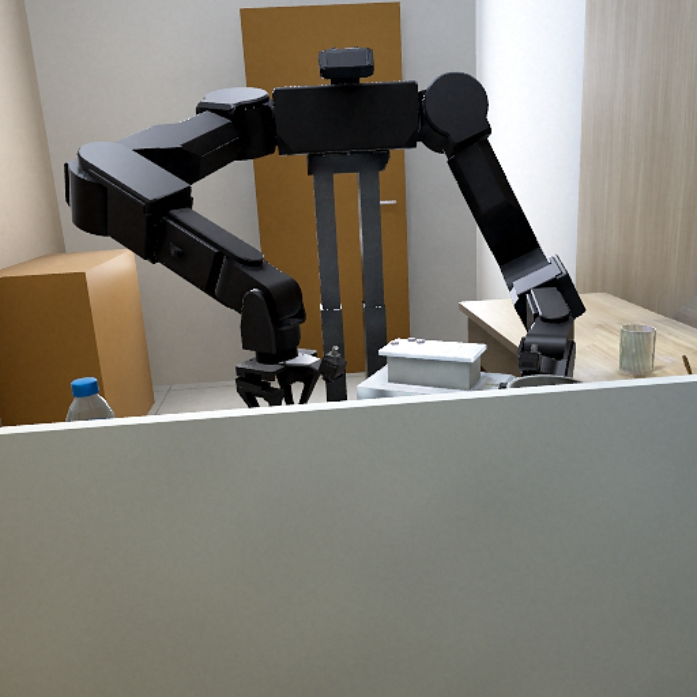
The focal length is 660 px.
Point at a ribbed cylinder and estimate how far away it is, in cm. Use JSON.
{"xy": [644, 339], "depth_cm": 136.8}
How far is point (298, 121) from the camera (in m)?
1.198
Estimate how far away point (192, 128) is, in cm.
109.7
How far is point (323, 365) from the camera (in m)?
0.836
